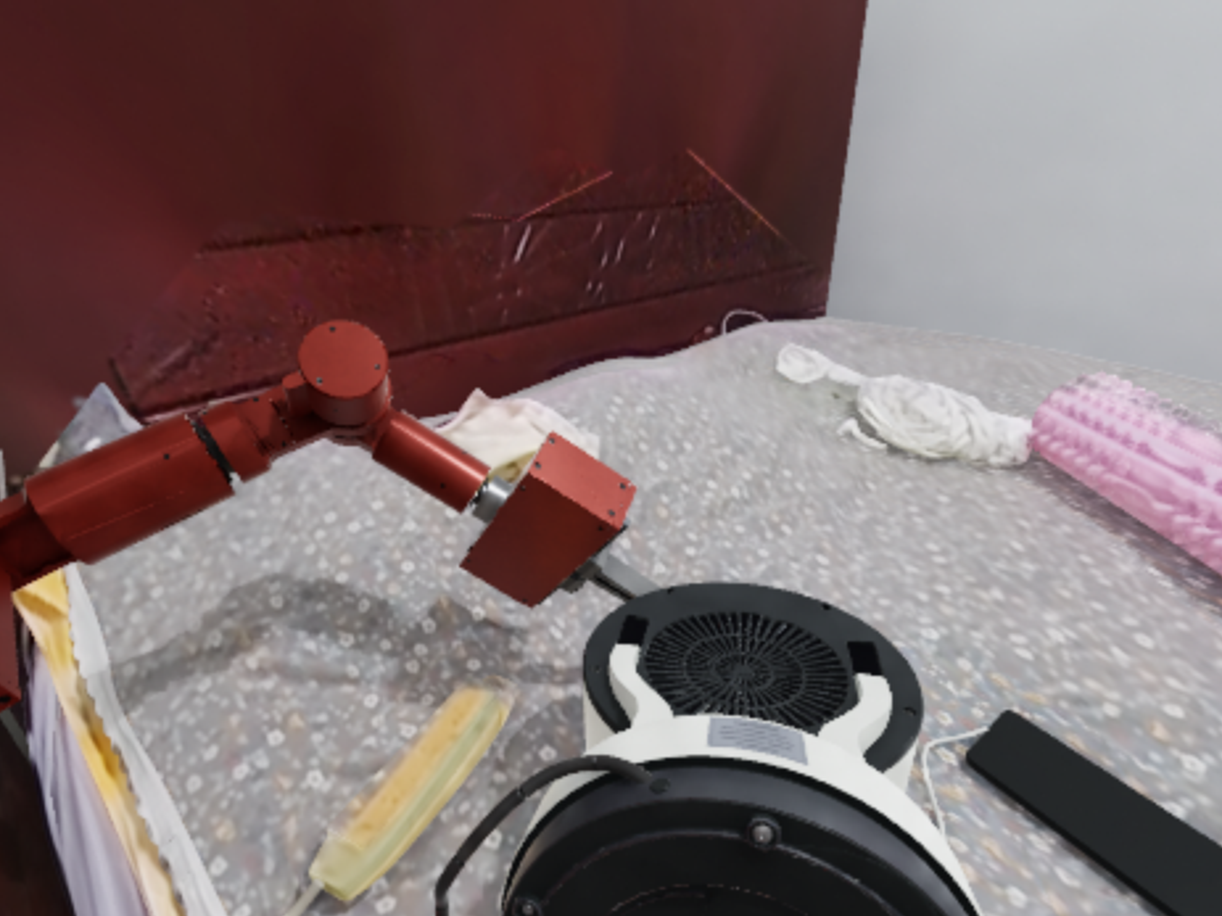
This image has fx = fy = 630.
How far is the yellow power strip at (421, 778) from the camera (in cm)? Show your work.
True size ≈ 19.2 cm
Edges: (323, 884), (512, 683)
Size in pixels = √((512 - 323)² + (884 - 683)²) = 276 px
Distance from the camera = focal length × true size / size in pixels = 630 × 19.2 / 276 = 43.8 cm
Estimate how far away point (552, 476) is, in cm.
42.0
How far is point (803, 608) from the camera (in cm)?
45.5
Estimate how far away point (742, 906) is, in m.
0.227
